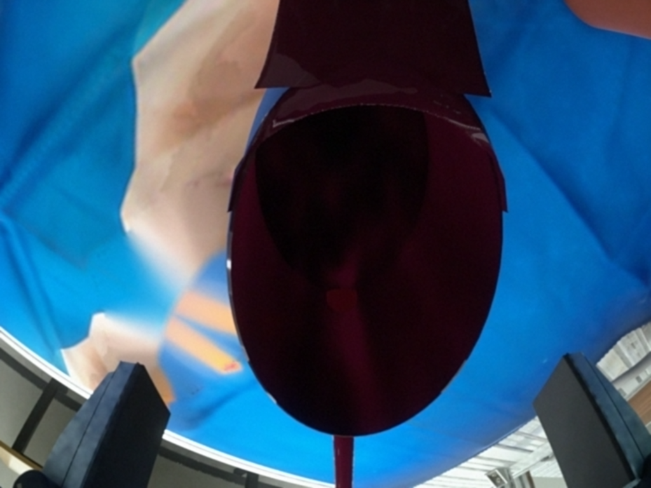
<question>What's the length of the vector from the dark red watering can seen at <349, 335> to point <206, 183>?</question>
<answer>Measured in 3D, the distance from the dark red watering can seen at <349, 335> to point <206, 183> is 13.4 cm.</answer>
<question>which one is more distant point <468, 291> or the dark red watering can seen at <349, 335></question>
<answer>Of point <468, 291> and the dark red watering can seen at <349, 335>, the one sitting further away is the dark red watering can seen at <349, 335>.</answer>
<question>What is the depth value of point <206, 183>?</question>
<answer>The distance from the camera to point <206, 183> is 21.2 cm.</answer>
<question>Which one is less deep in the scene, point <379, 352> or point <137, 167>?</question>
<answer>Out of point <379, 352> and point <137, 167>, closest to the camera is point <379, 352>.</answer>
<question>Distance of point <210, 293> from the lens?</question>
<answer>Looking through the camera, point <210, 293> is about 25.7 cm away.</answer>
